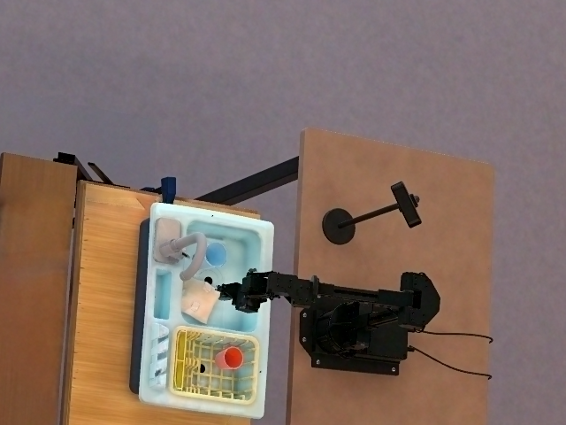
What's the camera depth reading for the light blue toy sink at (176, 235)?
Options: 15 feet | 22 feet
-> 15 feet
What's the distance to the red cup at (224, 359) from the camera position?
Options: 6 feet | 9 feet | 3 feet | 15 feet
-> 15 feet
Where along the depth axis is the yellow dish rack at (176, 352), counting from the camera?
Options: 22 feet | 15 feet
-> 15 feet
